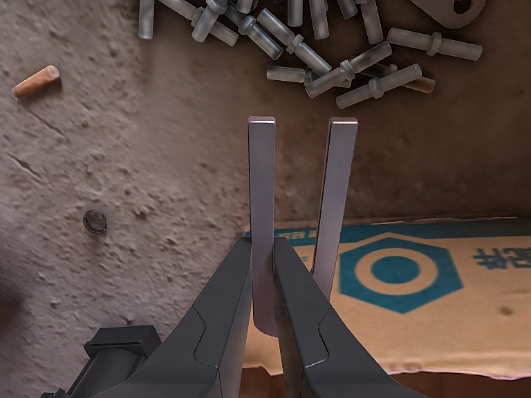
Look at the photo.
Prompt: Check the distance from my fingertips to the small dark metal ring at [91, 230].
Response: about 0.251 meters

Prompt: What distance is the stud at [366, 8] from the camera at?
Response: about 0.212 meters

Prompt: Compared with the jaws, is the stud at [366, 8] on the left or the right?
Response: right

